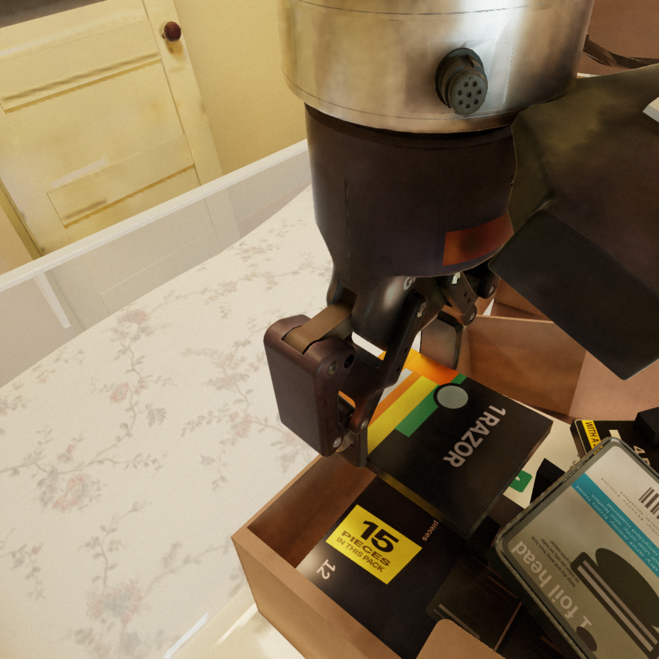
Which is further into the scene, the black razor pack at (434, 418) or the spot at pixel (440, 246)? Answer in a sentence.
The black razor pack at (434, 418) is deeper.
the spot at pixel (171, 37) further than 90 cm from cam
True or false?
True
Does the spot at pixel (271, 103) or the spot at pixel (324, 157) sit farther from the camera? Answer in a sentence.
The farther one is the spot at pixel (271, 103).
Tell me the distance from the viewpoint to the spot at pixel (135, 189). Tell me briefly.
166.0 cm or so.
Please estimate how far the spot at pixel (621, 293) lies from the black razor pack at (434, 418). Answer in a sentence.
It's about 18.4 cm.
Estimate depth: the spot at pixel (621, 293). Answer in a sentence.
I'd estimate 9.4 cm.
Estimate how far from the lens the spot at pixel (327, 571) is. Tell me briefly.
Maybe 28.6 cm.
